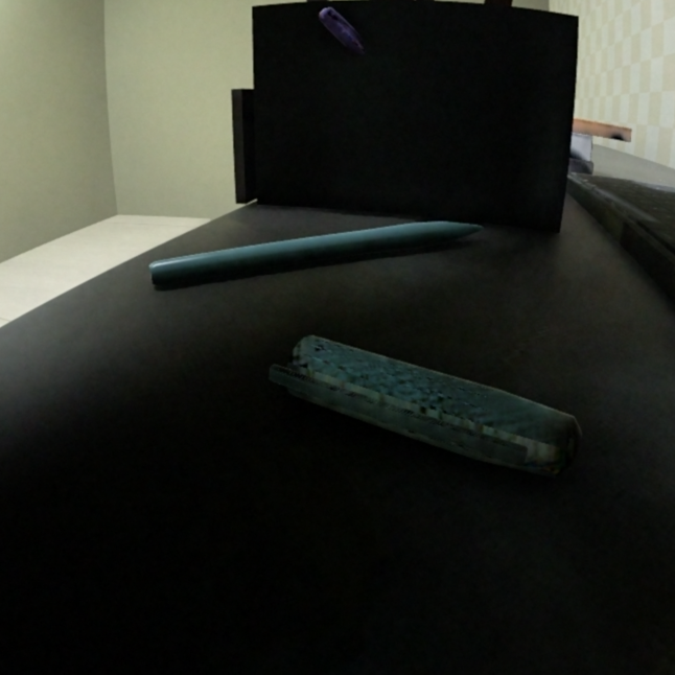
Query: Say the depth of the box @ (400, 112). A rough figure will do. Reply in plain English.
Result: From where the picture was taken, the box @ (400, 112) is about 0.20 metres away.
Query: Say the depth of the light blue pen cap @ (461, 409). A rough figure will do. Reply in plain English.
Result: From where the picture was taken, the light blue pen cap @ (461, 409) is about 0.07 metres away.
Query: Say the depth of the point at (668, 261). A rough figure will do. Reply in plain English.
Result: From where the picture was taken, the point at (668, 261) is about 0.14 metres away.
Query: Say the depth of the point at (511, 361). A rough figure will do. Reply in plain English.
Result: From where the picture was taken, the point at (511, 361) is about 0.10 metres away.
Query: Say the depth of the point at (328, 364). A rough figure will do. Reply in plain English.
Result: From where the picture was taken, the point at (328, 364) is about 0.08 metres away.
